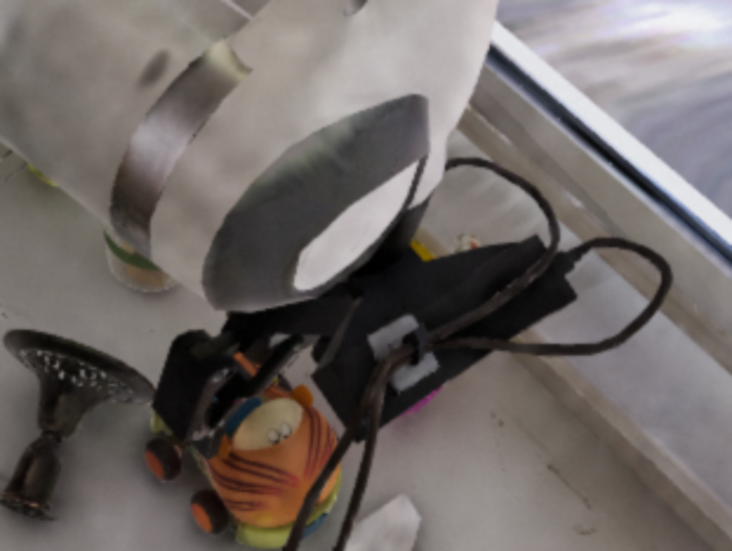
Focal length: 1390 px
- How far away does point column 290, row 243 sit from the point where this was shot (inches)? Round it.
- ~19 inches
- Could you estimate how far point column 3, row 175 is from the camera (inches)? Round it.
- ~37 inches
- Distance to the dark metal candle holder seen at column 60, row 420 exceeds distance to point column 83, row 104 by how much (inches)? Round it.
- ~12 inches
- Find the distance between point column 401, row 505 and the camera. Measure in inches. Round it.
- ~32 inches
